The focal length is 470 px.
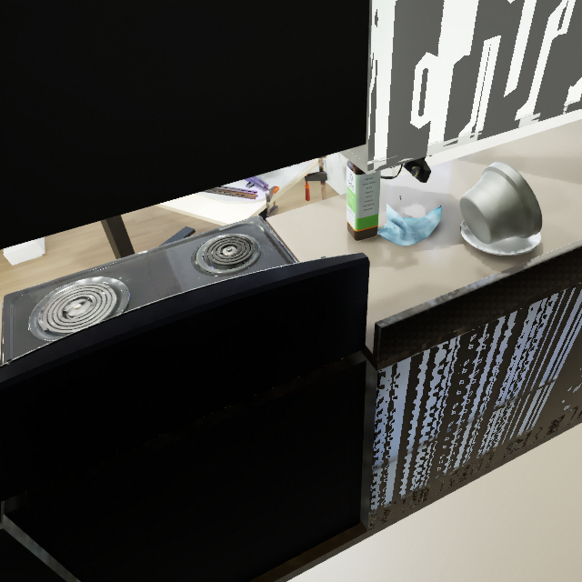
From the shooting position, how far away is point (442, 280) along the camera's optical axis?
1.182 m

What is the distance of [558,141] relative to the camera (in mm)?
1682

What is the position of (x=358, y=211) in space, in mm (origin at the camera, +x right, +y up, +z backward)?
(182, 214, -1264)

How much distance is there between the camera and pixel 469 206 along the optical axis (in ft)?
3.965

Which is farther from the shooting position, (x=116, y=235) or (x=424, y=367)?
(x=116, y=235)

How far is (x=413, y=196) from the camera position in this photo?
1485mm

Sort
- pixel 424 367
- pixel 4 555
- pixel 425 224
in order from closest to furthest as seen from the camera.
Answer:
1. pixel 4 555
2. pixel 424 367
3. pixel 425 224

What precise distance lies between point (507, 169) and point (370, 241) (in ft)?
1.272

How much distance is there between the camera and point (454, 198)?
1458 mm

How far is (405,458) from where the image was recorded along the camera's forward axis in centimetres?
140.3

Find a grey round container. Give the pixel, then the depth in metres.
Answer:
(496,209), 1.151 metres

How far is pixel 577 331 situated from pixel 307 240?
0.839 m

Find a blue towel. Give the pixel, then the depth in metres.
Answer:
(393, 231), 1.350 metres

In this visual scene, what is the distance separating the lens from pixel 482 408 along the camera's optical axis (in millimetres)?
1424

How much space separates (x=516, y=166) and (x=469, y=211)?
1.630 ft

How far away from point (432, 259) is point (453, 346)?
24.7 cm

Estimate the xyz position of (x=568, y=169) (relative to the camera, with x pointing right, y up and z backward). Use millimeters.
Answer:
(906, 396, -1532)

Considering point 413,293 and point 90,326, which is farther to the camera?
point 413,293

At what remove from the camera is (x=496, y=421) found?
153.3 centimetres
